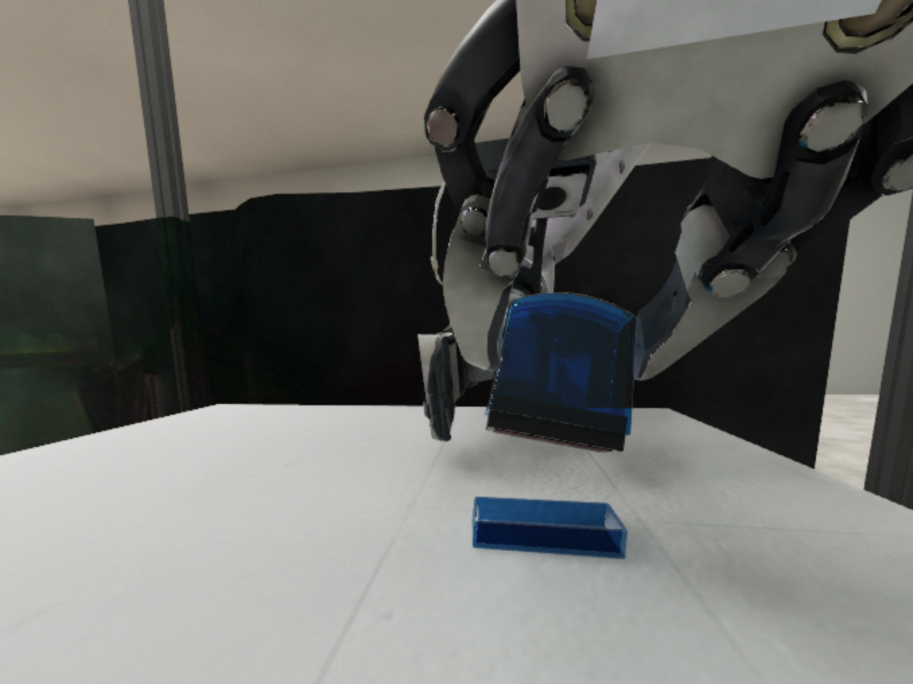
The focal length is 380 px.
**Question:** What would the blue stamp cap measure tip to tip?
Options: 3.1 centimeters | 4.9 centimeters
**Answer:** 4.9 centimeters

